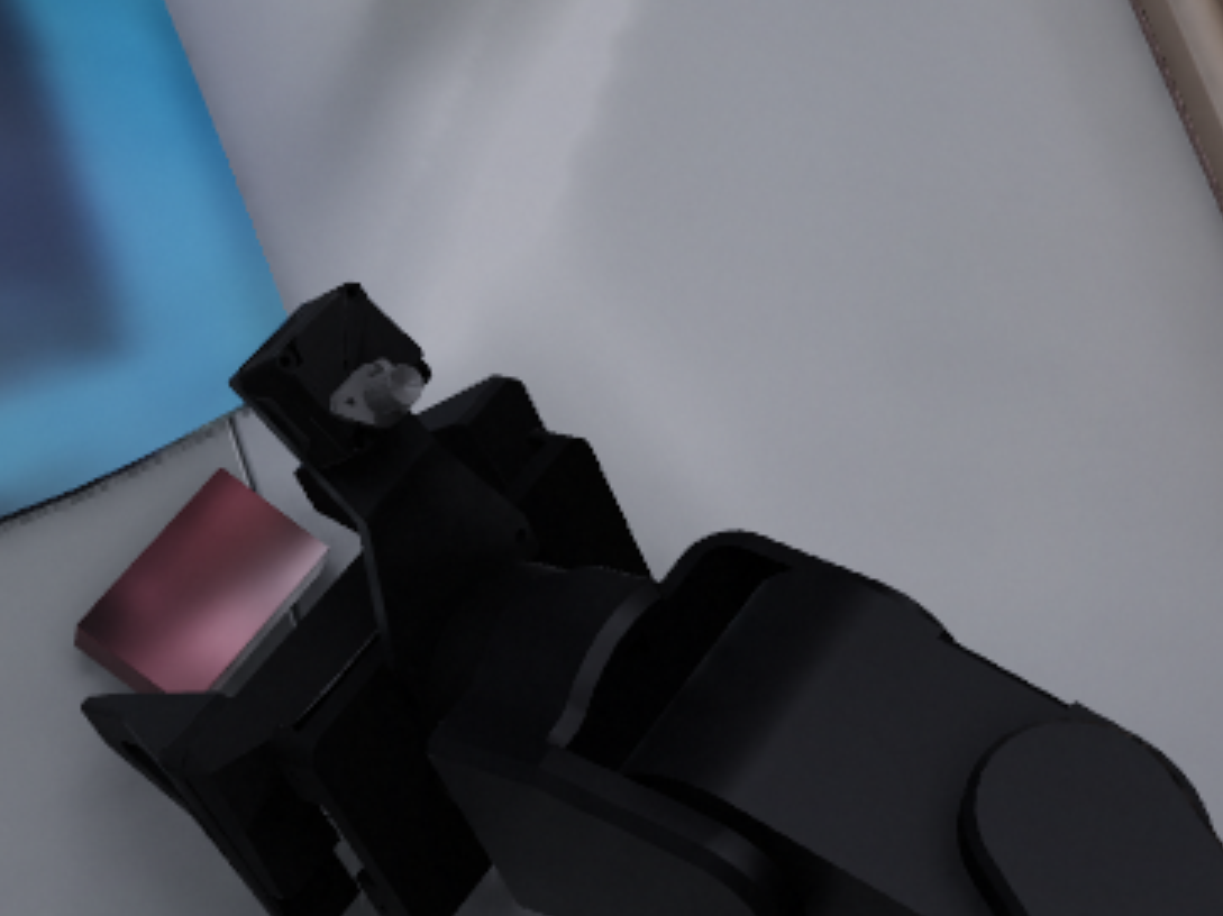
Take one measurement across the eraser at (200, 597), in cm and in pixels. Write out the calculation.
Physical span ≈ 5.9 cm
Endpoints: (123, 683), (279, 511)
Apparent span = √((279 - 123)² + (683 - 511)²) = 232 px
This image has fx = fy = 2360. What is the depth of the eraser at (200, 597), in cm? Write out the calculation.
Distance from the camera = focal length · physical span / apparent span = 2360 · 5.9 / 232 = 60.0 cm
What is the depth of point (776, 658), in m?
0.46
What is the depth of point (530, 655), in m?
0.48
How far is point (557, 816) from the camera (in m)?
0.47
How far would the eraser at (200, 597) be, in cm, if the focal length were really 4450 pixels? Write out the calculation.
Distance from the camera = focal length · physical span / apparent span = 4450 · 5.9 / 232 = 113.2 cm
